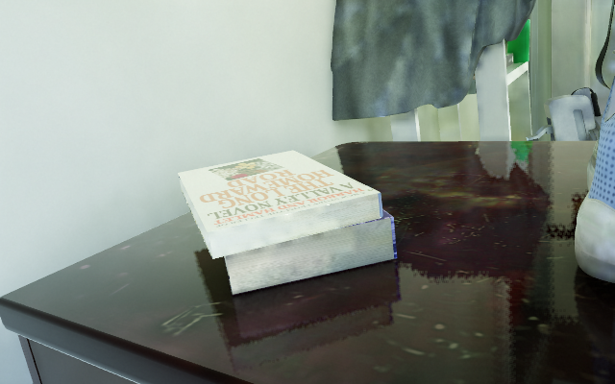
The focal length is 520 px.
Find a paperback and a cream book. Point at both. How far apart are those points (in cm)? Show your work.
Paperback: pixel (245, 278), depth ~ 31.3 cm
Cream book: pixel (255, 189), depth ~ 36.6 cm
Offset in the image plane ~ 5.4 cm
Depth offset = 36.6 - 31.3 = 5.3 cm
Distance = sqrt(offset in the image plane**2 + depth offset**2) = sqrt(5.4**2 + 5.3**2) = 7.6 cm
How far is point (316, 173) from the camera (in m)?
0.388
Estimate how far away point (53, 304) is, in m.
0.335
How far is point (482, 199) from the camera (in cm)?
42.3
